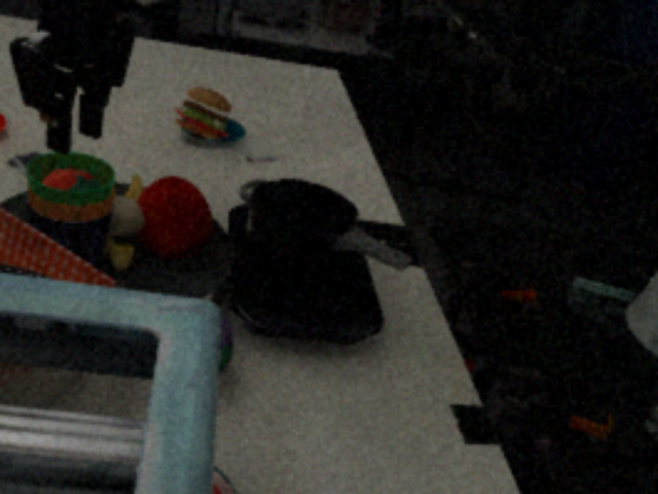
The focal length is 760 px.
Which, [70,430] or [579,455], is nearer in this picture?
[70,430]

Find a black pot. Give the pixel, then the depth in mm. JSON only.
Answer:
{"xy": [284, 247], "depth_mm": 773}

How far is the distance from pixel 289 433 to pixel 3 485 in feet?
0.907

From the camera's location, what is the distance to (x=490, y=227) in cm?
104.5

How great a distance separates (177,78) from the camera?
1.289 meters

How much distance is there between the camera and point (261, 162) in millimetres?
1077

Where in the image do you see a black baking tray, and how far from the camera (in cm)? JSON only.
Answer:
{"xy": [324, 311], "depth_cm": 78.7}

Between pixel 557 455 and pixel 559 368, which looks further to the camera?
pixel 559 368

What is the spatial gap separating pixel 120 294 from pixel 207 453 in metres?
0.119

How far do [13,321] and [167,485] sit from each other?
15.3 centimetres

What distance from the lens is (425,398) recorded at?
2.336ft

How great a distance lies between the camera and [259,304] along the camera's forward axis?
77.4cm

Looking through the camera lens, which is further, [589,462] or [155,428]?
[589,462]

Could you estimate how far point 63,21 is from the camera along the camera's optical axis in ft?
1.914

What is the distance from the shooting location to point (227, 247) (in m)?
0.800

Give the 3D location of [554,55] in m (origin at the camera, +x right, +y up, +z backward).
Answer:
(0.368, 0.311, -1.280)

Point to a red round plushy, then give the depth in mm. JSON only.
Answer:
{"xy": [167, 227], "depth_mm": 774}

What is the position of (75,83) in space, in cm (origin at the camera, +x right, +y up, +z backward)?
(-20.6, 13.2, -61.4)

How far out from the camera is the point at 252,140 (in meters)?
1.136

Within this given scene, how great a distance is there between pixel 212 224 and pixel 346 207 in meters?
0.149
